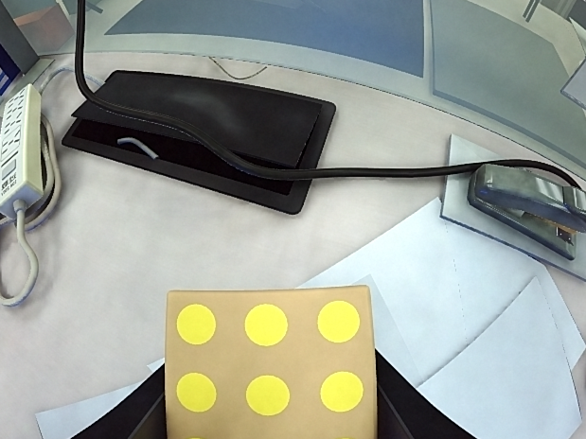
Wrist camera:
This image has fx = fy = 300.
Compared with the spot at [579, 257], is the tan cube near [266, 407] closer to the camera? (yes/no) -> Yes
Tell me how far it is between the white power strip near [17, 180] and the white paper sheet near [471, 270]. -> 370 millimetres
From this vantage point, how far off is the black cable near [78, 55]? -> 158 millimetres
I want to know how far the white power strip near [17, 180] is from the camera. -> 171 millimetres
